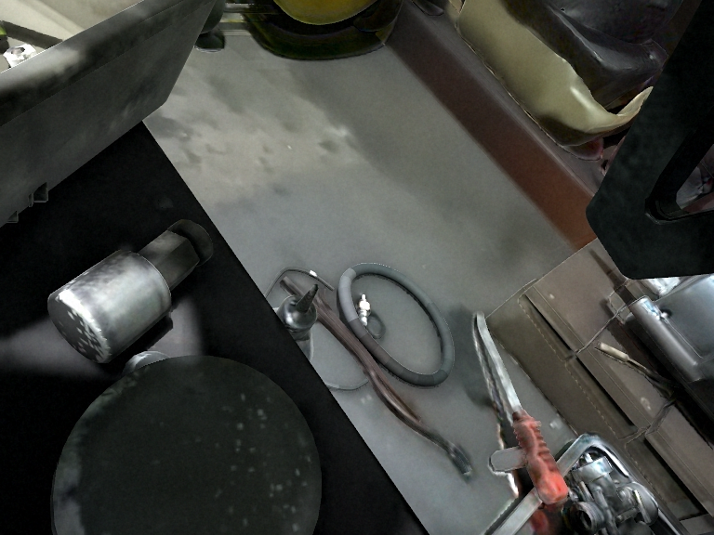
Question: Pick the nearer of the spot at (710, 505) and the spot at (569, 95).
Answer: The spot at (710, 505).

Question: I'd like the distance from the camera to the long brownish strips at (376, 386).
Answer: Approximately 54.2cm.

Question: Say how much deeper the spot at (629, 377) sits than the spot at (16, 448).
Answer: Approximately 46.1cm.

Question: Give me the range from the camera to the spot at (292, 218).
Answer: Approximately 63.3cm.

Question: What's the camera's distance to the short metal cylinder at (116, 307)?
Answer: Approximately 11.8cm.

